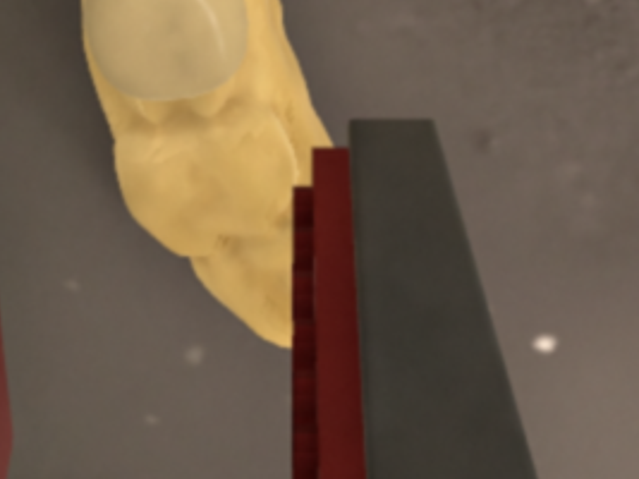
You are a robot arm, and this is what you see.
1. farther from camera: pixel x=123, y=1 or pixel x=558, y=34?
pixel x=558, y=34
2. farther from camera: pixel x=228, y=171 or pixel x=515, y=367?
pixel x=515, y=367
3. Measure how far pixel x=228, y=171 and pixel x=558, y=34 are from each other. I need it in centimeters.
2.7 centimeters
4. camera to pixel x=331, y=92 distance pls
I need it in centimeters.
13.2 centimeters
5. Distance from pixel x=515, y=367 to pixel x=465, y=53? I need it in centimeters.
2.9 centimeters
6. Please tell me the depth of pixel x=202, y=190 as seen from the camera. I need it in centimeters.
12.0 centimeters
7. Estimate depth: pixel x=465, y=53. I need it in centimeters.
13.0 centimeters
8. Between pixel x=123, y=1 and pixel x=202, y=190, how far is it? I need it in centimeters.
1.7 centimeters
